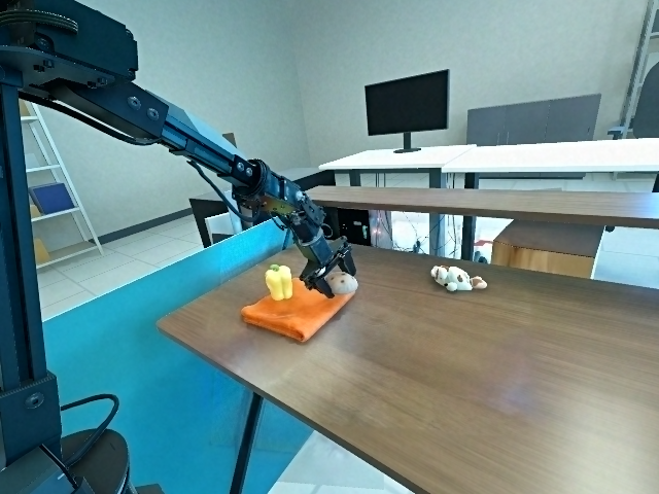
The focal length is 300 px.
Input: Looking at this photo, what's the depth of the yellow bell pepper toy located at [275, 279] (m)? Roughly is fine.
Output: 0.52 metres
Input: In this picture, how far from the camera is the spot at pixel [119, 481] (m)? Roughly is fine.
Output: 0.21 metres
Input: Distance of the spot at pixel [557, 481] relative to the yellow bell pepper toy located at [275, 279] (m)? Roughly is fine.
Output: 0.41 metres
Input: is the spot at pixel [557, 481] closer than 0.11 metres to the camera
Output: no
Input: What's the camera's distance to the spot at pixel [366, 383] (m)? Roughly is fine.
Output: 0.38 metres
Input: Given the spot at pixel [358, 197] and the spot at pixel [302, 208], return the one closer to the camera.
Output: the spot at pixel [302, 208]
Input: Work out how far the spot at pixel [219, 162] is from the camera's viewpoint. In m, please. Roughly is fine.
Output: 0.30 metres
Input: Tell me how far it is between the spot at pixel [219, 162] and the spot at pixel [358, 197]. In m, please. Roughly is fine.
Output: 0.45 metres
